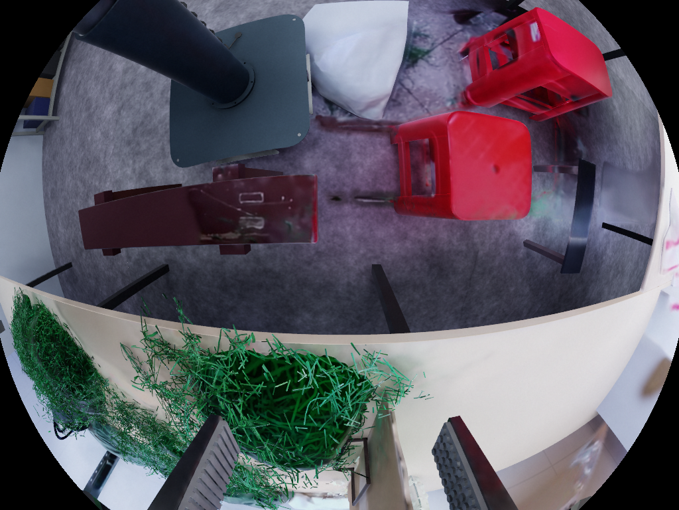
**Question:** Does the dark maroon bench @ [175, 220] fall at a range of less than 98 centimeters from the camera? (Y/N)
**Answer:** Y.

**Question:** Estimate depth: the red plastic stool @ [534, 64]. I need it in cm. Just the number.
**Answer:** 41.0

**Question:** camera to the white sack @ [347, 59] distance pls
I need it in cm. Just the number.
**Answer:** 65.8

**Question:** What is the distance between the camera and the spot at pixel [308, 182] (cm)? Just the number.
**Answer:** 46.1

